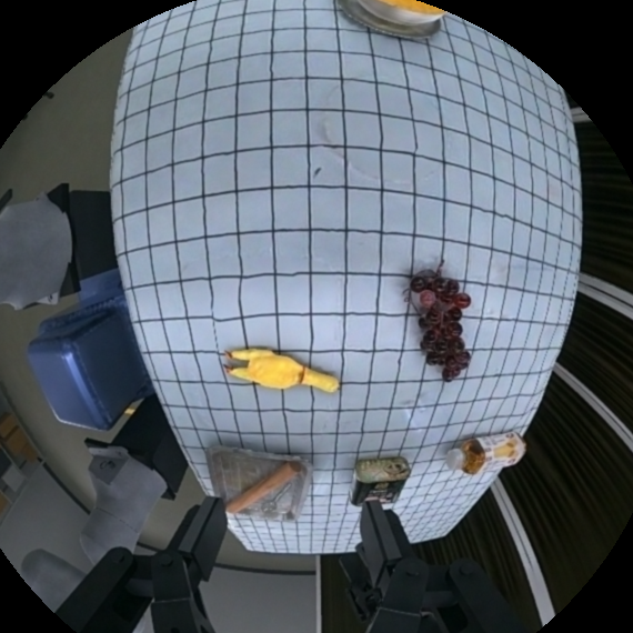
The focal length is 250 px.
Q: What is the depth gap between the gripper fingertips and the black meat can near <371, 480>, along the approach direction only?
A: 9.3 in
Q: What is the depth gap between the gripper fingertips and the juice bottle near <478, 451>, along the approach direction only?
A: 8.9 in
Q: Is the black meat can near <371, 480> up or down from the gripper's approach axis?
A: down
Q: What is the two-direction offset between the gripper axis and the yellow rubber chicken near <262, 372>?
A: 1.7 in to the left and 1.0 in up
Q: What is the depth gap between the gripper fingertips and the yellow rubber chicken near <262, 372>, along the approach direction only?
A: 7.4 in
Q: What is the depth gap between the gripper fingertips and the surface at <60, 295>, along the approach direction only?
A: 6.8 in
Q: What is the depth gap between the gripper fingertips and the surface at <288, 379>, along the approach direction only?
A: 7.6 in
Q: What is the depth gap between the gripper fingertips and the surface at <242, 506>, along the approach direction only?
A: 11.7 in
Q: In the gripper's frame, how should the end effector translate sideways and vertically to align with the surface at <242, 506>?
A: 4.9 in to the left and 11.3 in down
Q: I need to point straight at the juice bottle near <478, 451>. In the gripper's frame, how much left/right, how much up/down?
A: 12.0 in to the right and 5.2 in down
